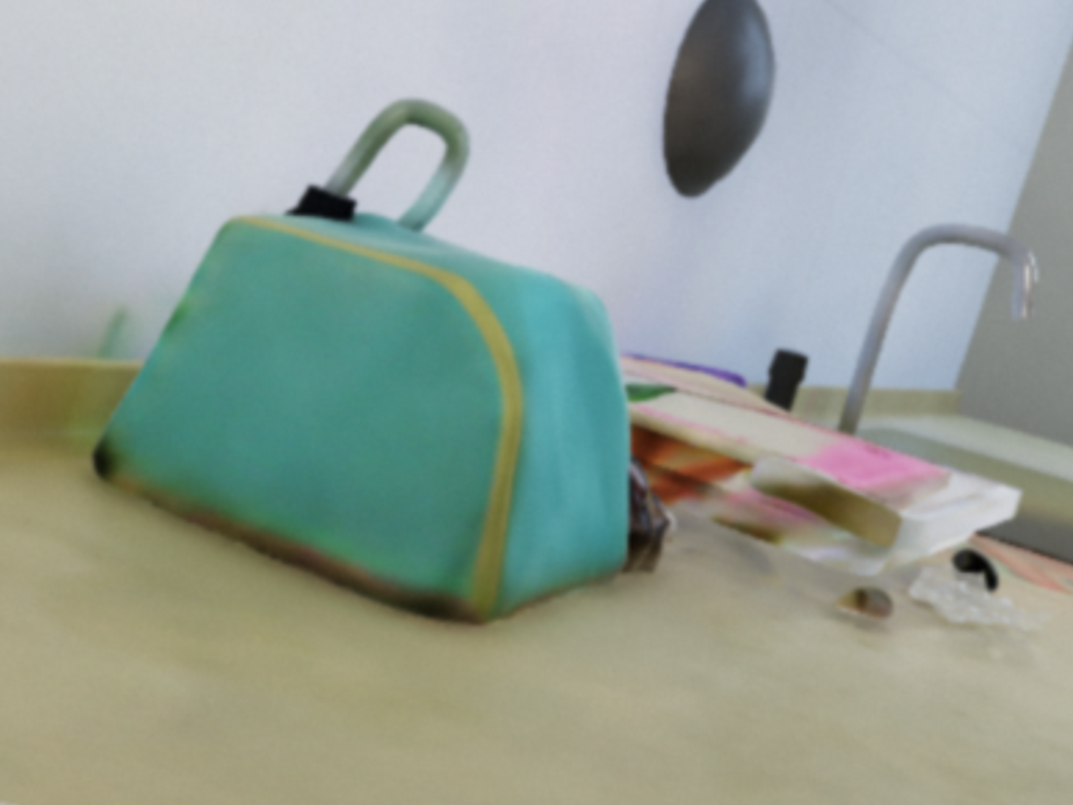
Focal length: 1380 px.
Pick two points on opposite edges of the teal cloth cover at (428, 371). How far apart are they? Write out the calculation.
Physical span ≈ 25.5 cm
Opposite edges: (202, 258), (627, 471)
Apparent span = √((627 - 202)² + (471 - 258)²) = 475 px
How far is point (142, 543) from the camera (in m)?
0.664
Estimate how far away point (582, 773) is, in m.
0.521
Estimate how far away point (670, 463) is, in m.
0.911
